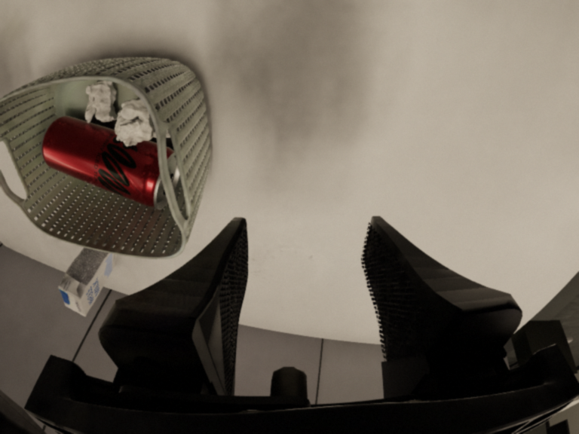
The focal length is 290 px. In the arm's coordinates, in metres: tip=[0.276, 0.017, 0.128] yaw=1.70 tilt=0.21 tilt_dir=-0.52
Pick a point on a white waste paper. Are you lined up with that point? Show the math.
White waste paper: pixel (140, 129)
Where the gripper would land: (319, 121)
Gap right in the picture ≈ -0.128 m
Gap up in the picture ≈ 0.014 m, after correcting for the viewing angle (in raw pixels, the point is below the landing spot)
Picture right, in the arm's axes = (cos(yaw), sin(yaw)) = (cos(1.70), sin(1.70)) = (-0.129, 0.992)
Picture up, in the arm's axes = (-sin(yaw), cos(yaw)) = (-0.992, -0.129)
Move = gap right × picture right + gap up × picture up = -0.128 × (-0.129, 0.992) + 0.014 × (-0.992, -0.129) = (0.003, -0.129) m
Target = tip + move = (0.276, 0.017) + (0.003, -0.129) = (0.279, -0.112) m
Length of the move = √(0.003² + (-0.129)²) = 0.129 m
Lined up (within 0.02 m)? 0.129 ≥ 0.02, so no
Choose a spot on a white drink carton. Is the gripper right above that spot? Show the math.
White drink carton: pixel (88, 270)
Where the gripper would land: (319, 121)
Gap right in the picture ≈ -0.284 m
Gap up in the picture ≈ -0.172 m
Picture right, in the arm's axes = (cos(yaw), sin(yaw)) = (cos(1.70), sin(1.70)) = (-0.129, 0.992)
Picture up, in the arm's axes = (-sin(yaw), cos(yaw)) = (-0.992, -0.129)
Move = gap right × picture right + gap up × picture up = -0.284 × (-0.129, 0.992) + (-0.172) × (-0.992, -0.129) = (0.207, -0.260) m
Target = tip + move = (0.276, 0.017) + (0.207, -0.260) = (0.483, -0.243) m
Length of the move = √(0.207² + (-0.260)²) = 0.332 m
Lined up (within 0.02 m)? 0.332 ≥ 0.02, so no
